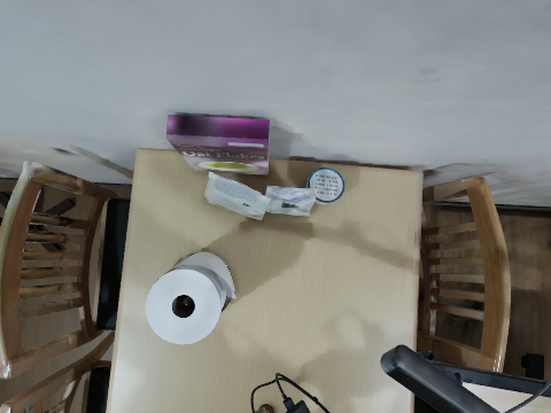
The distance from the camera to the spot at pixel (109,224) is 1.353 m.
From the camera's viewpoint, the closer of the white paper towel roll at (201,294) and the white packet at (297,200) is the white paper towel roll.
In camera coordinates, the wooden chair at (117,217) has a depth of 1.357 m.
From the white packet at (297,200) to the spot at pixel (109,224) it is 0.706 m.
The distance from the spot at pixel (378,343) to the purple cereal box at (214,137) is 0.671 m.
